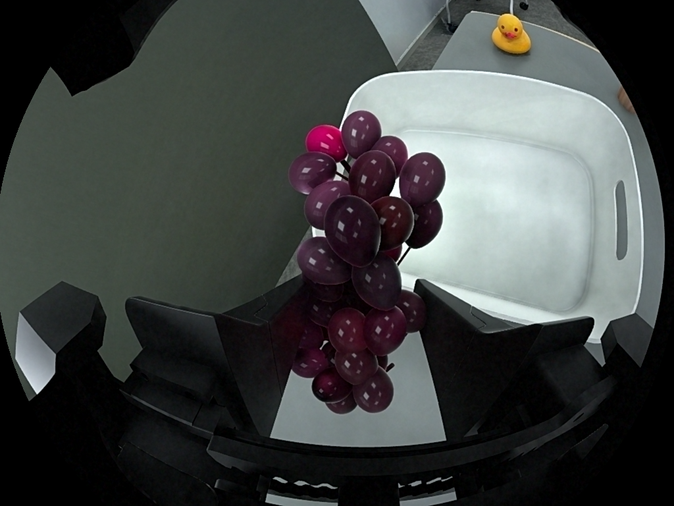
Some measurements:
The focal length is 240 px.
Which has the larger distance to the camera, the yellow rubber duck at column 500, row 43 or the dark purple grapes at column 341, row 306?
the yellow rubber duck
Estimate the camera's range to the surface at column 230, row 294.
about 1.150 m
Any idea how far the surface at column 548, row 223 is from the yellow rubber duck at column 500, row 43?
about 0.281 m
Which one is more in the foreground, the surface at column 470, row 130 or the surface at column 574, row 269?
the surface at column 574, row 269
Give me the depth of the surface at column 468, row 41.
about 0.234 m
what's the real distance the surface at column 205, row 198 to the dark purple grapes at column 341, row 306
about 0.886 m
Is the surface at column 205, row 198 in front of the surface at column 548, row 223, as seen from the camera? Write 1 for yes and 0 for no.
0
